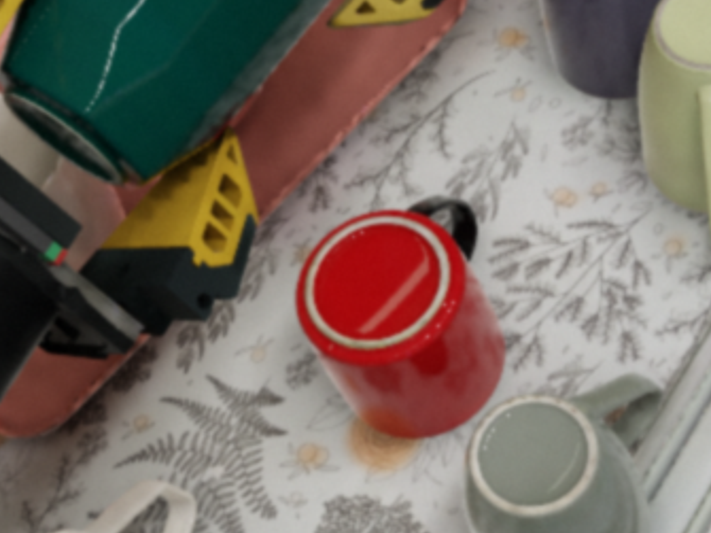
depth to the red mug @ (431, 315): 0.535 m.
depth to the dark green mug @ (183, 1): 0.392 m.
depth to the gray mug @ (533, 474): 0.471 m.
